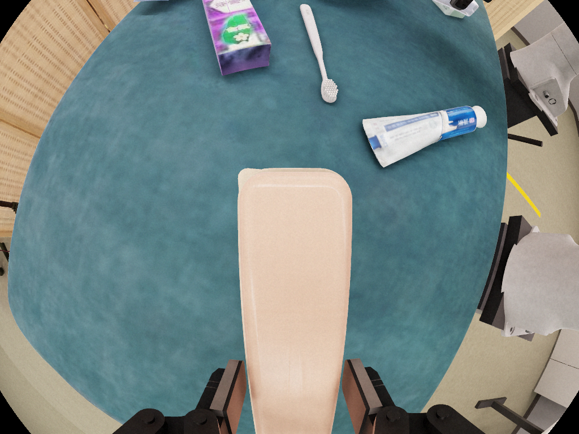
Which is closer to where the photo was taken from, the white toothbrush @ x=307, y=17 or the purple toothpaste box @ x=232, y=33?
The purple toothpaste box is nearer.
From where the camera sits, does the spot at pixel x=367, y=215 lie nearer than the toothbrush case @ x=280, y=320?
no
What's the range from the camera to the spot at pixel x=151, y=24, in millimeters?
About 223 mm.
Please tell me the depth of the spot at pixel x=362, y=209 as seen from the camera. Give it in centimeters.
23 cm.
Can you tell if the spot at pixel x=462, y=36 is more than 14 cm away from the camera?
yes
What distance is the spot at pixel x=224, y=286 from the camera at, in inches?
About 8 in from the camera.
